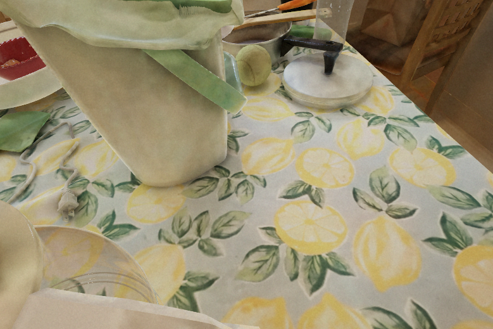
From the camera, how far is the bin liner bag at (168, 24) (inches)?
8 in

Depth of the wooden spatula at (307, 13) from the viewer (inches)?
21 in

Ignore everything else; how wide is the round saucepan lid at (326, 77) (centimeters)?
9 cm

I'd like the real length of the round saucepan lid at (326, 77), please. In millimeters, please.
150 mm

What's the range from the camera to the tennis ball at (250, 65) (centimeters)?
45 cm

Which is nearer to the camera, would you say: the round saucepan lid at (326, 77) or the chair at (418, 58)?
the round saucepan lid

